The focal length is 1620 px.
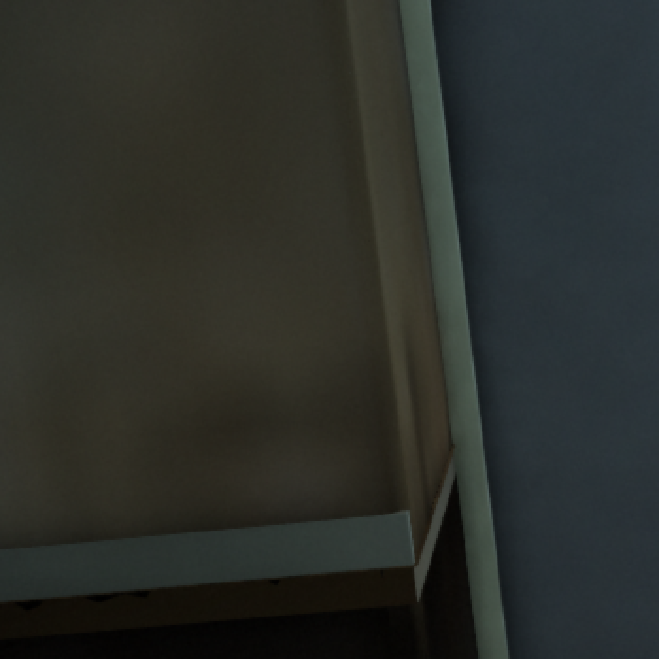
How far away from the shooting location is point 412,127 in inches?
83.63

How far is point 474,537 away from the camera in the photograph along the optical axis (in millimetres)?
2220

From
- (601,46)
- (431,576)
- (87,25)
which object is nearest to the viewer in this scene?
(87,25)

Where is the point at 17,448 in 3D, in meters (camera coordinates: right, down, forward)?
(-0.321, 0.123, 1.671)

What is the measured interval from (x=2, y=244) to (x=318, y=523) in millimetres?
427

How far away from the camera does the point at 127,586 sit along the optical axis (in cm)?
167.4

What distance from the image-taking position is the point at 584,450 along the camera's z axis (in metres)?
2.219

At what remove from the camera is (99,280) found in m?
1.634

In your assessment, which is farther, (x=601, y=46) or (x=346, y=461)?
(x=601, y=46)

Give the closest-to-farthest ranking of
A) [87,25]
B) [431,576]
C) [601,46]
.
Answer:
[87,25]
[431,576]
[601,46]

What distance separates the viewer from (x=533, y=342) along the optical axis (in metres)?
2.208

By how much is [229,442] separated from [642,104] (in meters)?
0.834

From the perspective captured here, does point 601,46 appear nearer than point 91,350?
No

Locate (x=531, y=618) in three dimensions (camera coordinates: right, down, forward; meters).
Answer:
(0.283, 0.405, 2.263)

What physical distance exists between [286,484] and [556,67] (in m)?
0.803

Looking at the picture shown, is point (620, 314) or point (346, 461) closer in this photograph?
point (346, 461)

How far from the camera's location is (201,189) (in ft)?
5.268

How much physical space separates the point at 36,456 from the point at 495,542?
81.0 cm

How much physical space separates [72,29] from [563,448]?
3.167 feet

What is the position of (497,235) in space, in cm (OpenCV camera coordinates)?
(22.9, -12.9, 219.5)

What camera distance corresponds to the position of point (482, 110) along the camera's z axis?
2.174 metres

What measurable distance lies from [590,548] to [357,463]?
28.35 inches

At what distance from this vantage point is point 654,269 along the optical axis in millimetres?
2171
